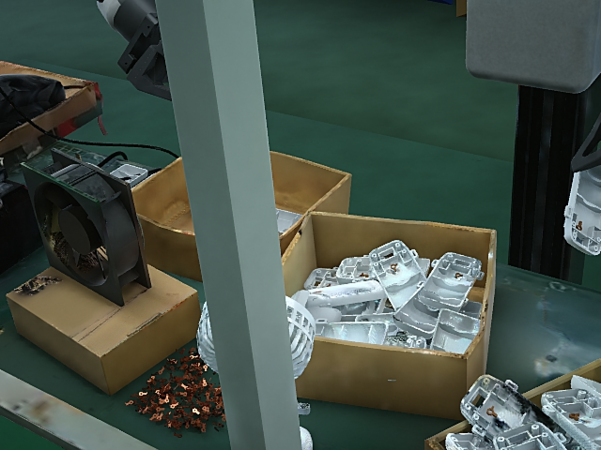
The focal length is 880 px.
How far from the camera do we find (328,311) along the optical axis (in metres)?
0.845

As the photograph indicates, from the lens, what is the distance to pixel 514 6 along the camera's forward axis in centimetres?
110.0

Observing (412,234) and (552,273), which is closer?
(412,234)

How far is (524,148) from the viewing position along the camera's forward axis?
1323mm

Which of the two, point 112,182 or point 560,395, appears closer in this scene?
point 560,395

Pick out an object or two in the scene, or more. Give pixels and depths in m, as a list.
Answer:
- black fan (67, 217): 0.845 m
- small brown cardboard box (69, 336): 0.821 m

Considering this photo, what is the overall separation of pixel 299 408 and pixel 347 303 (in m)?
0.193

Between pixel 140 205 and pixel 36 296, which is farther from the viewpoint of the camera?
pixel 140 205

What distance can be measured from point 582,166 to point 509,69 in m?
0.408

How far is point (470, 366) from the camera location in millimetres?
730

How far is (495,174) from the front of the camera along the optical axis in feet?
8.560

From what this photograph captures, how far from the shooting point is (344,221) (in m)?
0.922

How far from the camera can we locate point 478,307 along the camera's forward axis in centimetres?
84.8

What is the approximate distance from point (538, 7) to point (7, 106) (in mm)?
722

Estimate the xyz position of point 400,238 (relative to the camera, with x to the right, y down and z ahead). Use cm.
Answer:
(10.3, 1.4, 91.2)

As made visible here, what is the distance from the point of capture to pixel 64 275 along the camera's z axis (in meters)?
0.905

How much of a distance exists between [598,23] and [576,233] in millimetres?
429

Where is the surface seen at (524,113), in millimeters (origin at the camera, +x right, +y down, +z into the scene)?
(329, -163, 1295)
